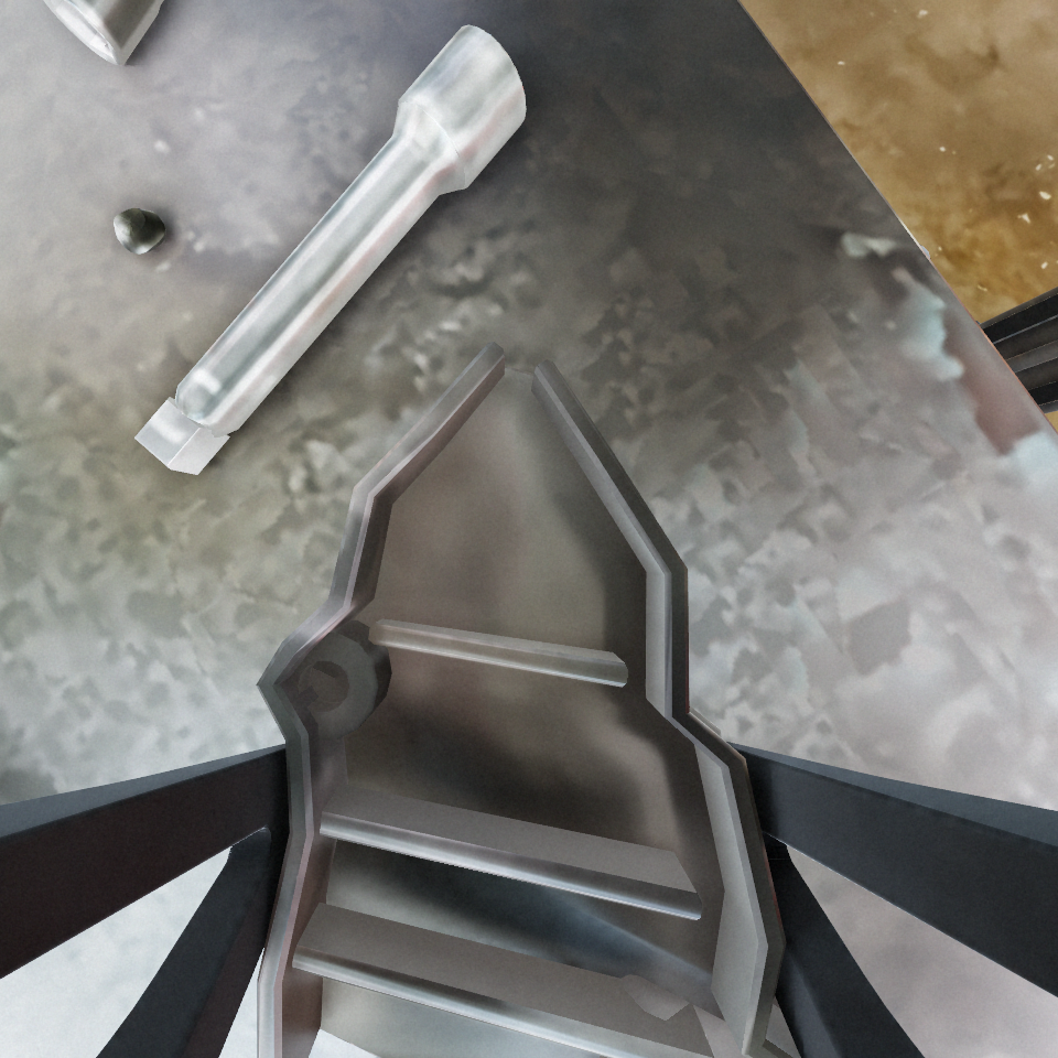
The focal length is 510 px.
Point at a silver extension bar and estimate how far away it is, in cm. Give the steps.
Position in the image: (455, 147)
Edge pixels: (161, 461), (509, 55)
Size in the image = √((509 − 161)² + (461 − 55)²) = 535 px
True size ≈ 12.9 cm
Distance from the camera = focal length × true size ÷ size in the image = 510 × 12.9 ÷ 535 = 12.3 cm
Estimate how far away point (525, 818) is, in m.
0.080
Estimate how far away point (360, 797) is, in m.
0.081
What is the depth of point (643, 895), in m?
0.067
